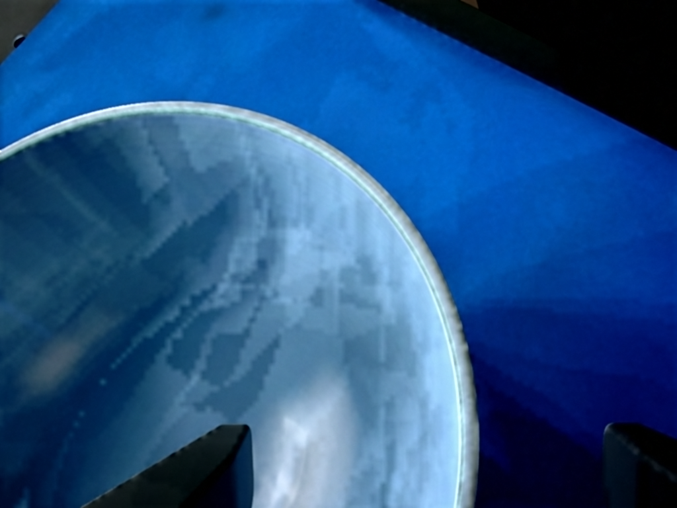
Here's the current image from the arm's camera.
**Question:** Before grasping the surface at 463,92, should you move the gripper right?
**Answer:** yes

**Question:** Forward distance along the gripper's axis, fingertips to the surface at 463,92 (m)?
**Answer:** 0.154m

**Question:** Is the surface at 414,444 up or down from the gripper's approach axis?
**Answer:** down

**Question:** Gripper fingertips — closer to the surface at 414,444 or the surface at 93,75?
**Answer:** the surface at 414,444

